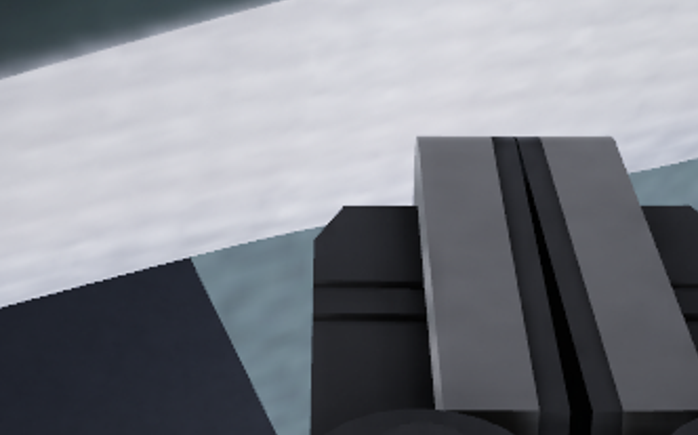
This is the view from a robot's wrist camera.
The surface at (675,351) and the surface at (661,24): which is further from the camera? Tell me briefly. The surface at (661,24) is more distant.
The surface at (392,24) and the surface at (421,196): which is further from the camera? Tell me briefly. The surface at (392,24) is more distant.
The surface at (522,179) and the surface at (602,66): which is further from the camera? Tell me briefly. The surface at (602,66) is more distant.
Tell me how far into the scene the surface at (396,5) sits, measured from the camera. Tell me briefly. That's 295 millimetres.
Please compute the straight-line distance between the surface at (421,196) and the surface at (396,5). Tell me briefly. They're about 174 millimetres apart.
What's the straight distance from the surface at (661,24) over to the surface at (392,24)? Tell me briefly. My estimate is 54 millimetres.
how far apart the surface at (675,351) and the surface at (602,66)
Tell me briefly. ~225 millimetres
